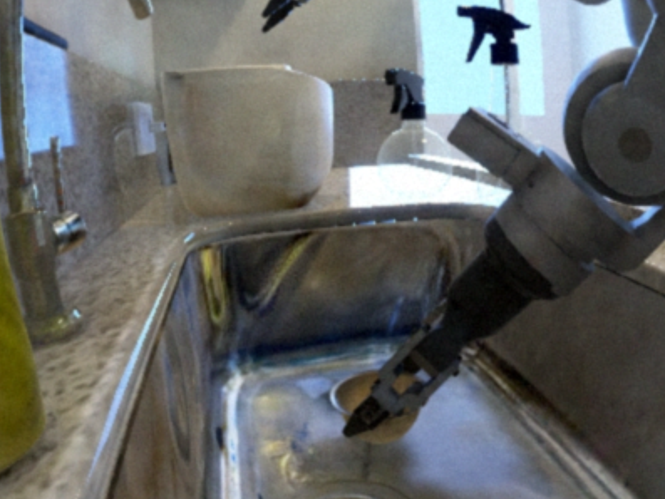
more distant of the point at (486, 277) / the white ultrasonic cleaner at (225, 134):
the white ultrasonic cleaner at (225, 134)
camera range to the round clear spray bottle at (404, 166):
22.8 in
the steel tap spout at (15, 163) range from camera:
8.4 in
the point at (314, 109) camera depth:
20.6 in
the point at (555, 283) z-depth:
10.8 in
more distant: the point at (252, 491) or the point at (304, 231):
the point at (304, 231)
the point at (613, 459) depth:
13.2 in
